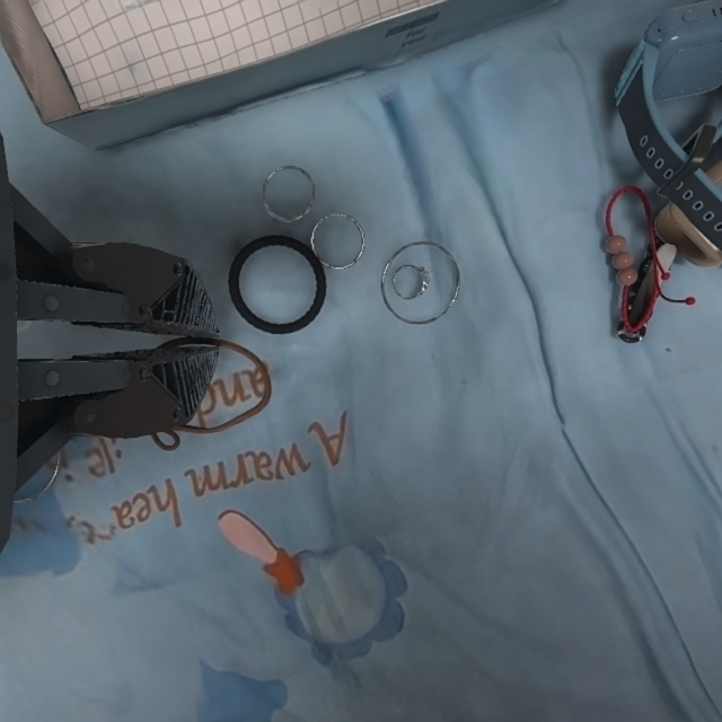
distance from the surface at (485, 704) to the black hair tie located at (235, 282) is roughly 10.2 in
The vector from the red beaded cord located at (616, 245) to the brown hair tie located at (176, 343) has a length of 8.8 in.
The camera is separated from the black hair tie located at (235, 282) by 8.9 in.
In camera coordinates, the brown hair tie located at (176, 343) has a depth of 7.7 in.
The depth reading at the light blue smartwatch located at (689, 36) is 6.4 in.
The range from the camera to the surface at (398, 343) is 9.2 in.
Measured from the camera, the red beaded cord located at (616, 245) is 8.0 in away.
